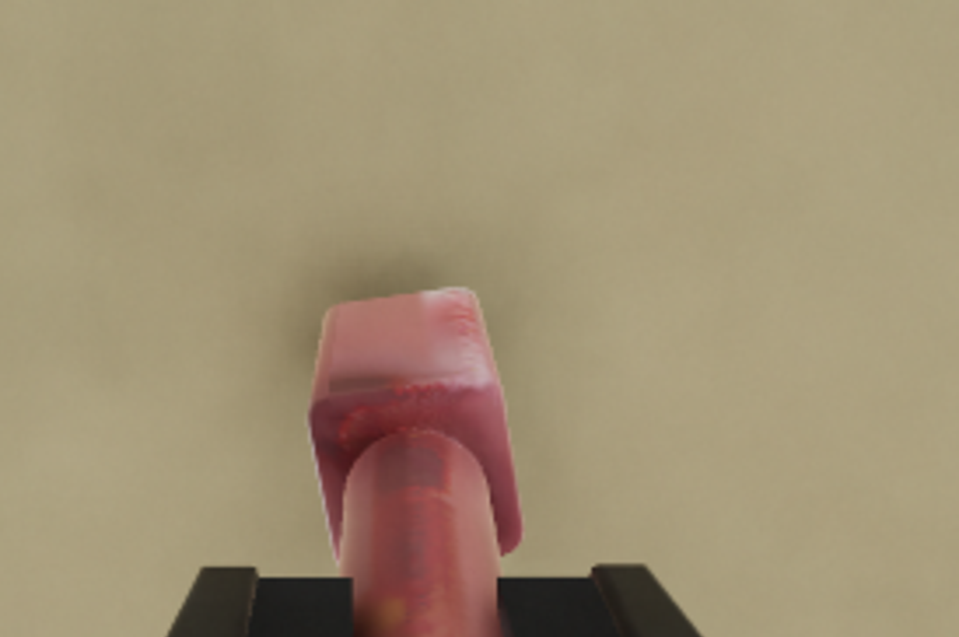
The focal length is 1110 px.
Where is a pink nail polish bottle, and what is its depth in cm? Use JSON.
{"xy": [407, 337], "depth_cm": 12.9}
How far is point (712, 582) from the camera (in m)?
0.176
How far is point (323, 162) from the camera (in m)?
0.162
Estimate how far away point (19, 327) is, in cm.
16.5
